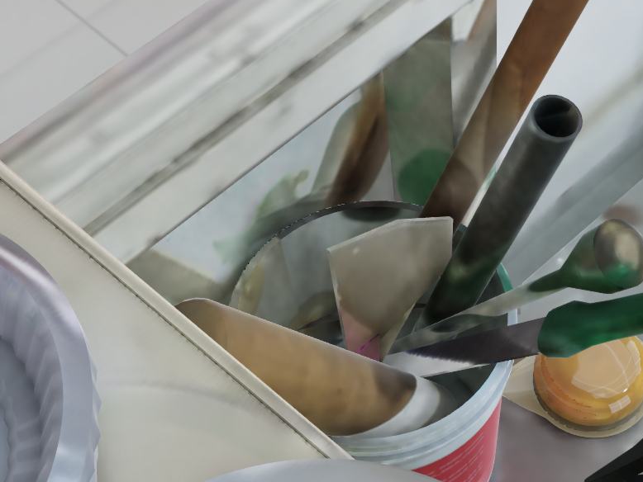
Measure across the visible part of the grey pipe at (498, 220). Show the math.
Actual size ≈ 2.9 cm
Opposite edges: (476, 209), (519, 232)
Apparent size = √((519 − 476)² + (232 − 209)²) = 49 px
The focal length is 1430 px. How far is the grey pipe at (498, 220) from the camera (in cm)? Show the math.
Distance from the camera = focal length × actual size ÷ apparent size = 1430 × 2.9 ÷ 49 = 84.6 cm
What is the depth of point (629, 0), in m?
1.153
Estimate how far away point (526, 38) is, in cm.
85.7
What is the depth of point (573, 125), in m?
0.763
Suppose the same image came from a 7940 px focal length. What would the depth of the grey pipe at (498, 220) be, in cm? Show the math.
Distance from the camera = focal length × actual size ÷ apparent size = 7940 × 2.9 ÷ 49 = 469.9 cm
